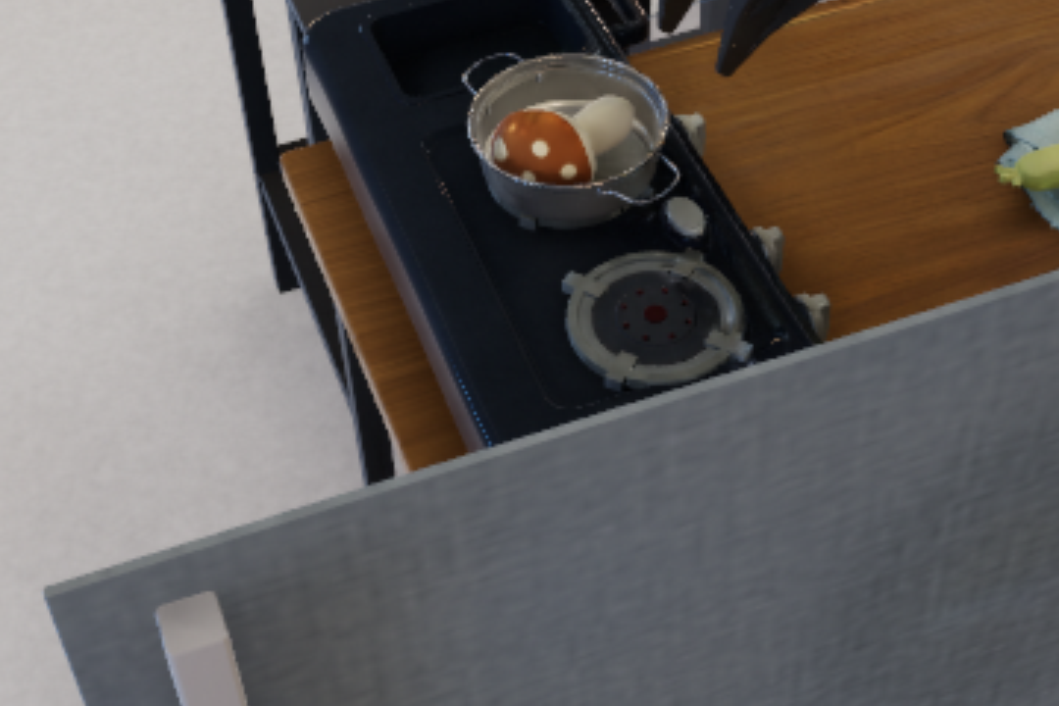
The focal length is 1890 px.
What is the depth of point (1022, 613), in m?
0.77
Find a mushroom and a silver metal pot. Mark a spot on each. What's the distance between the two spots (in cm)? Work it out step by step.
Mushroom: at (569, 139), depth ≈ 89.9 cm
Silver metal pot: at (630, 169), depth ≈ 89.8 cm
Gap across the image ≈ 3.2 cm
Depth gap = 89.9 - 89.8 = 0.1 cm
Distance = √(gap across the image² + depth gap²) = √(3.2² + 0.1²) = 3.2 cm
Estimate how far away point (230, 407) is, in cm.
180.6
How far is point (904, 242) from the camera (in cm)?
95.8
